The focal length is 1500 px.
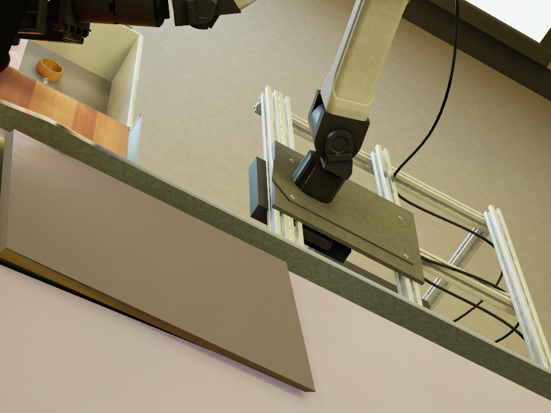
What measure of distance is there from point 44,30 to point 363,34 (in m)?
0.389

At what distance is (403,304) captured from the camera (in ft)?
5.169

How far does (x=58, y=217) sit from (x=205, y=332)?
16.7 cm

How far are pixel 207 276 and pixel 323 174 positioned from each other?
57.8 cm

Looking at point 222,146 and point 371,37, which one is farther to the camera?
point 222,146

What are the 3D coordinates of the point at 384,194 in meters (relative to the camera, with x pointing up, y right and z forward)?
(0.017, 0.158, 2.170)

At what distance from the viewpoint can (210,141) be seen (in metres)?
3.544

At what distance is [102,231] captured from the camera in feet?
4.428

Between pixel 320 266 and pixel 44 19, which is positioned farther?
pixel 44 19

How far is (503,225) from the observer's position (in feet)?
7.531

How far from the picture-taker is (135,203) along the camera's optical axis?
142.8 centimetres

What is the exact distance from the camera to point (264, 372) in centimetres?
131.7

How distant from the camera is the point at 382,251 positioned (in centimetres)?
194.5

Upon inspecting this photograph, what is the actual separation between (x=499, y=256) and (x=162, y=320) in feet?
3.404

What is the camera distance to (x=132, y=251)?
4.428ft

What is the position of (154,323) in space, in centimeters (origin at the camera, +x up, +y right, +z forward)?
(-10.0, -10.4, 128.4)

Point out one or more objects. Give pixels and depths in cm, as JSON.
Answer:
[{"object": "flat rectangular panel", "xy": [203, 271], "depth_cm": 139.1}, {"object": "wooden ring", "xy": [53, 73], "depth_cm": 221.6}]
